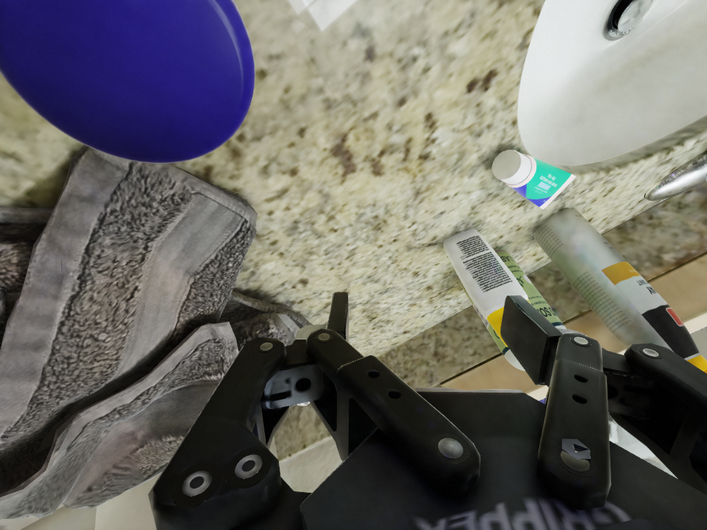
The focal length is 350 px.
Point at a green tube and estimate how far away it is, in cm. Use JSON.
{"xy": [540, 181], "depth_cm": 28.8}
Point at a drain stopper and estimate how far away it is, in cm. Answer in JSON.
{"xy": [630, 16], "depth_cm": 37.9}
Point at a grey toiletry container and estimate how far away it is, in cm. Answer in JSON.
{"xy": [630, 295], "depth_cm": 31.5}
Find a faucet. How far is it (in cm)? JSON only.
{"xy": [682, 180], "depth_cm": 38.5}
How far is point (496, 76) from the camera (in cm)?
21.7
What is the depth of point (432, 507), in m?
0.06
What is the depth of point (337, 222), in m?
0.28
